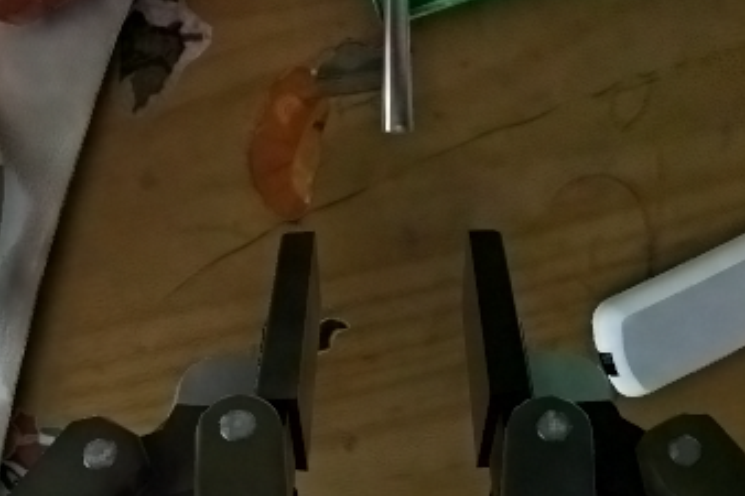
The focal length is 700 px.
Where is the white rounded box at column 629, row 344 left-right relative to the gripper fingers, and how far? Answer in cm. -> Right by 8.3 cm
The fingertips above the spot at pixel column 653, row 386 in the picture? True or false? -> True
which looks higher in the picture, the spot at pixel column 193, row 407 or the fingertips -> The fingertips
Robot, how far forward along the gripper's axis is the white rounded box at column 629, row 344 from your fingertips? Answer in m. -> 0.053 m
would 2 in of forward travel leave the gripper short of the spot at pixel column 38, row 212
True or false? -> True
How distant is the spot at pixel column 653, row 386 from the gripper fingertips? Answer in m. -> 0.149 m
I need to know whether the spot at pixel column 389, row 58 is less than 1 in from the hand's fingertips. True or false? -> False
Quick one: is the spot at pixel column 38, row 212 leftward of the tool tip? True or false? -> True
